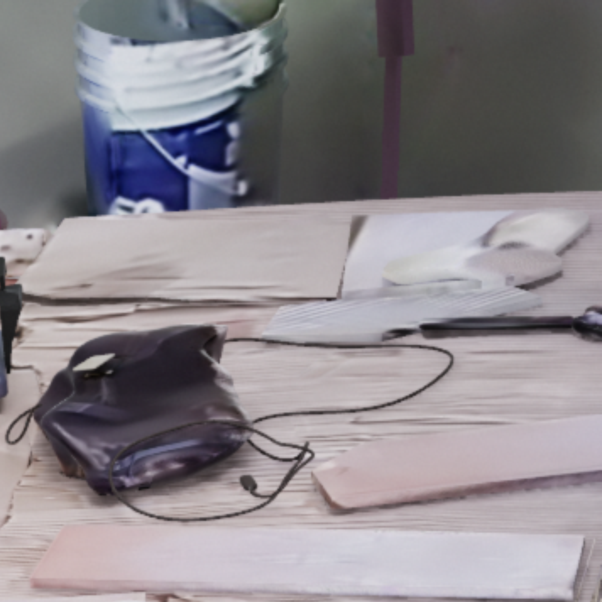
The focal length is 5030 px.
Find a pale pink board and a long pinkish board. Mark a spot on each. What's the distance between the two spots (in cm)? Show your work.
Pale pink board: pixel (420, 464), depth ≈ 432.5 cm
Long pinkish board: pixel (215, 553), depth ≈ 420.4 cm
Difference across the image ≈ 19.7 cm
Depth difference = 432.5 - 420.4 = 12.1 cm
Total distance = √(difference across the image² + depth difference²) = √(19.7² + 12.1²) = 23.1 cm
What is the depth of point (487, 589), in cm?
408.6
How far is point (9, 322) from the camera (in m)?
4.586
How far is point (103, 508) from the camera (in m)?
4.354
